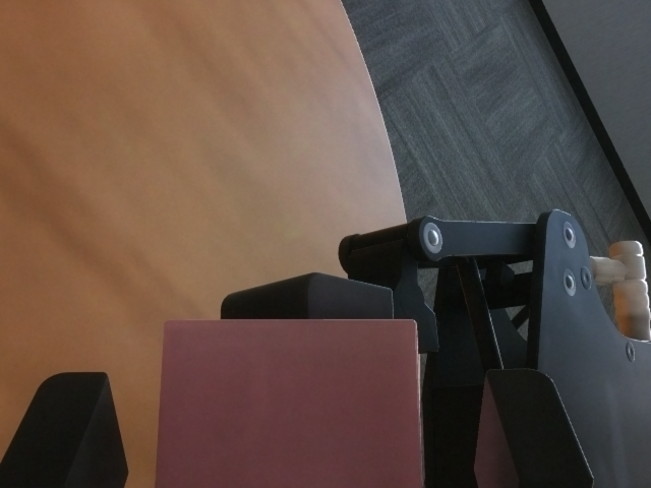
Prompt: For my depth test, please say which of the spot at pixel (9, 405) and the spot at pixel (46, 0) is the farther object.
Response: the spot at pixel (46, 0)

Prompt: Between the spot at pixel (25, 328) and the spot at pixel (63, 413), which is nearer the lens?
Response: the spot at pixel (63, 413)

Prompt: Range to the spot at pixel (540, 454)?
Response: 7.7 cm

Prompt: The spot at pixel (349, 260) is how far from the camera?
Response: 12.1 cm

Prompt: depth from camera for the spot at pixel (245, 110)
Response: 29.6 cm

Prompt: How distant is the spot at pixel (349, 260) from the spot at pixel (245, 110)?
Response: 18.9 cm

